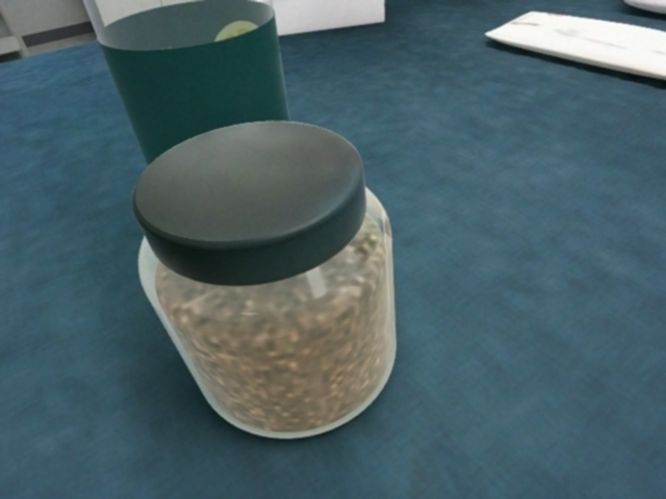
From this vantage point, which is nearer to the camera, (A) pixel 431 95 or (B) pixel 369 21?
(A) pixel 431 95

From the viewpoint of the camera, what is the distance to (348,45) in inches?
19.01

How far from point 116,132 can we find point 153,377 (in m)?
0.25

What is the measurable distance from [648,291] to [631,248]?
0.03m

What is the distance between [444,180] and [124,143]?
237mm

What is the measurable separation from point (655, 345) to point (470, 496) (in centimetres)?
9.8

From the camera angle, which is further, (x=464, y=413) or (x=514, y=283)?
(x=514, y=283)

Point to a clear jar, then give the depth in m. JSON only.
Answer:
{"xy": [280, 363], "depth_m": 0.127}

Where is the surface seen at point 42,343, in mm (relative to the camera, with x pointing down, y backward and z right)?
(41, -203, -128)

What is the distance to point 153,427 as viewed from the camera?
169 millimetres

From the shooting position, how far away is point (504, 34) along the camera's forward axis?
1.432 feet

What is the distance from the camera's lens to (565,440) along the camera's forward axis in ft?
0.51

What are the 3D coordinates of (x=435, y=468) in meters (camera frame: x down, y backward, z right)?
(0.071, -0.150, 0.033)

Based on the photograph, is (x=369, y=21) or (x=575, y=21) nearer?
(x=575, y=21)

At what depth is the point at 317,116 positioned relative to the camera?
0.36 m

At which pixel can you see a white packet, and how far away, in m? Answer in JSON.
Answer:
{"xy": [624, 38], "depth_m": 0.393}

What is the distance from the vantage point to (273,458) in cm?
15.7

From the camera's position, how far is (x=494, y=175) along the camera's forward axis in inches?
10.93

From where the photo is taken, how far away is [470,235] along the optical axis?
0.778 ft
